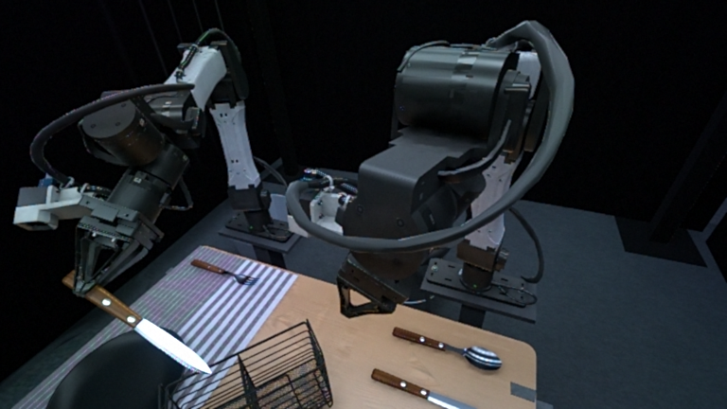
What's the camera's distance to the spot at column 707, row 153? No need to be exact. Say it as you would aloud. one hundred thirty-eight centimetres
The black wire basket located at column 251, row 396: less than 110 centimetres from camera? yes
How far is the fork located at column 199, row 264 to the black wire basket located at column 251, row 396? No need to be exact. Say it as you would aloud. forty-two centimetres
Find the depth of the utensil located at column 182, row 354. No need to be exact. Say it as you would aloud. thirty-eight centimetres
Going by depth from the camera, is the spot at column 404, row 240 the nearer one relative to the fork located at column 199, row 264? yes
